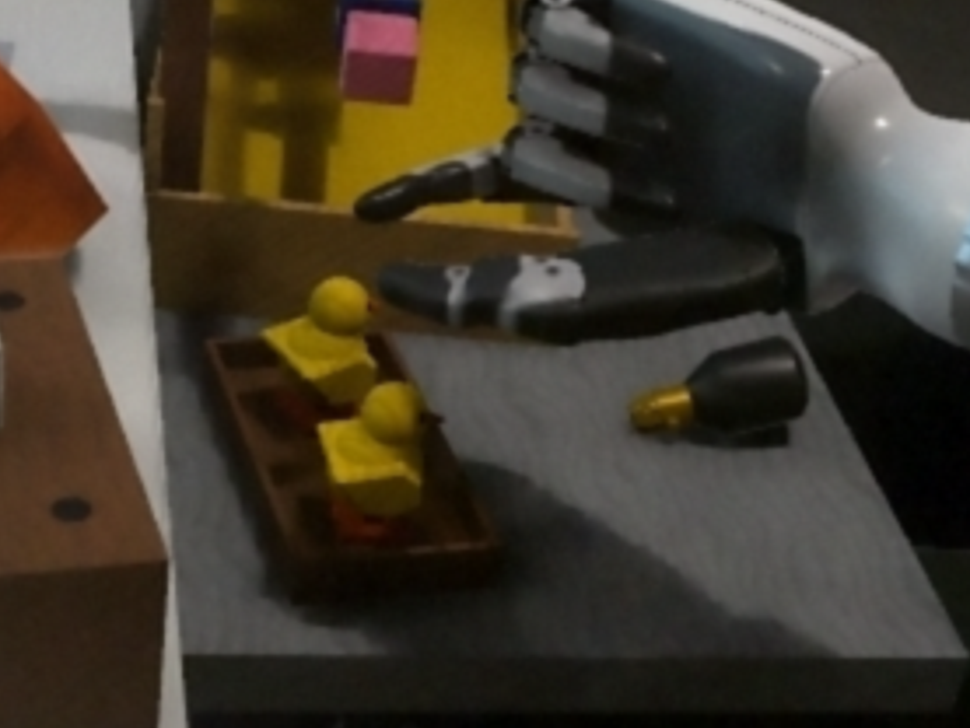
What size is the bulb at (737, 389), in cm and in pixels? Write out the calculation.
Real size ≈ 5.9 cm
Opposite edges: (630, 416), (804, 373)
Size in pixels = √((804 − 630)² + (416 − 373)²) = 179 px
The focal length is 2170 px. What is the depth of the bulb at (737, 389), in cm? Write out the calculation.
Distance = focal length × real size ÷ size in pixels = 2170 × 5.9 ÷ 179 = 71.5 cm
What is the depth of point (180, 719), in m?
0.502
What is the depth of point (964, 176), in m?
0.524
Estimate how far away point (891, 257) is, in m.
0.541
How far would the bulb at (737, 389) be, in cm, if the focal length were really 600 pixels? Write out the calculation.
Distance = focal length × real size ÷ size in pixels = 600 × 5.9 ÷ 179 = 19.8 cm
